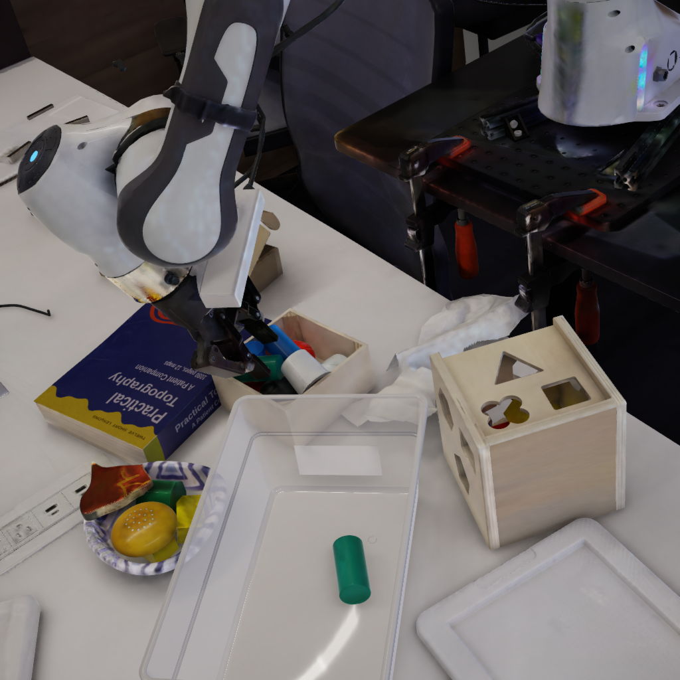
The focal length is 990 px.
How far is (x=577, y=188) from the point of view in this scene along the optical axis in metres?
1.125

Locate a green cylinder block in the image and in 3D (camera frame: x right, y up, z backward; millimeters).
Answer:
[359,584], at (18, -225, -911)

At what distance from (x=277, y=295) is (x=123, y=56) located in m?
1.583

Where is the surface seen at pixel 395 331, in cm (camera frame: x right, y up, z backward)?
(6.9, 1.0, -124.0)

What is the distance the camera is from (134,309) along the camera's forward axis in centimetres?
137.6

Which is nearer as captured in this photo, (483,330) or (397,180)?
(483,330)

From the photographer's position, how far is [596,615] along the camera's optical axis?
0.874 m

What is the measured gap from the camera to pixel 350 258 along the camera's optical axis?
1382 millimetres

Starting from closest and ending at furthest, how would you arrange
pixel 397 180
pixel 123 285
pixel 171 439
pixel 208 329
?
pixel 123 285 < pixel 208 329 < pixel 171 439 < pixel 397 180

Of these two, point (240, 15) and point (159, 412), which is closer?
point (240, 15)

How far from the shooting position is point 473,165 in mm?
1205

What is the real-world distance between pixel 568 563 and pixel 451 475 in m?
0.164

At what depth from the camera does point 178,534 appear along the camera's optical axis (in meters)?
1.005

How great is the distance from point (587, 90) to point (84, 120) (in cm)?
106.2

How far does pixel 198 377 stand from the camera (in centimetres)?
116.6

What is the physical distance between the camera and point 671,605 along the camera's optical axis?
86.3cm

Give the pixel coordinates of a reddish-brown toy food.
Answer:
(127,481)

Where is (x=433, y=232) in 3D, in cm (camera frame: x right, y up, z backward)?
(11.9, 13.7, -126.0)

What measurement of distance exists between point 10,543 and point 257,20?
0.632 meters
